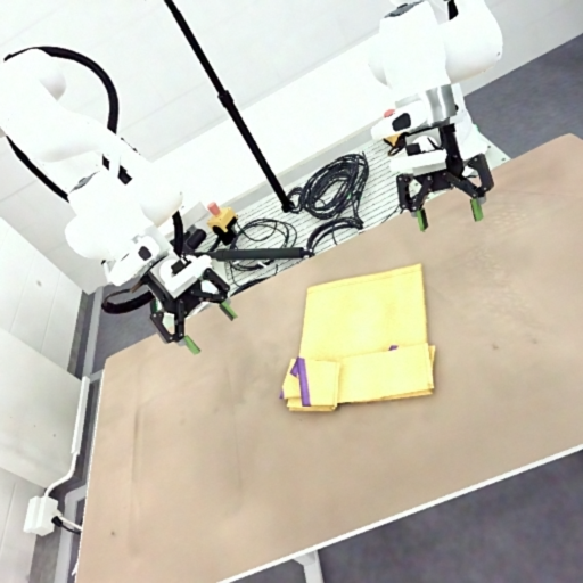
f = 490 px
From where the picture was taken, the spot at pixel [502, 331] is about 812 millimetres away.
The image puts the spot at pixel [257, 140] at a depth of 1823 millimetres.
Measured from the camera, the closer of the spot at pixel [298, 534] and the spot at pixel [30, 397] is the spot at pixel [298, 534].
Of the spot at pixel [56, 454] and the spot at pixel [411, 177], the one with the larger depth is the spot at pixel [56, 454].
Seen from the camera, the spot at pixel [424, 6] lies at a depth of 714 millimetres.
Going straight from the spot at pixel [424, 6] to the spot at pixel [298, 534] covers 808 millimetres.
